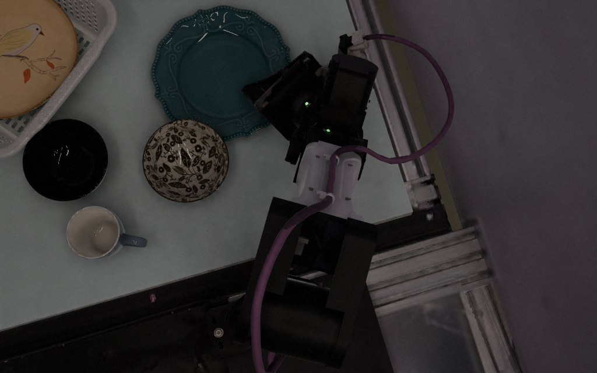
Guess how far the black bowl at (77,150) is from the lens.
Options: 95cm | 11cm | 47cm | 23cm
95cm
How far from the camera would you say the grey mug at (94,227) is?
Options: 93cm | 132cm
93cm
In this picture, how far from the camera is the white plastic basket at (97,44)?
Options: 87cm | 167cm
87cm
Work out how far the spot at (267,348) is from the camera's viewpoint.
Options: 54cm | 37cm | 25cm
54cm
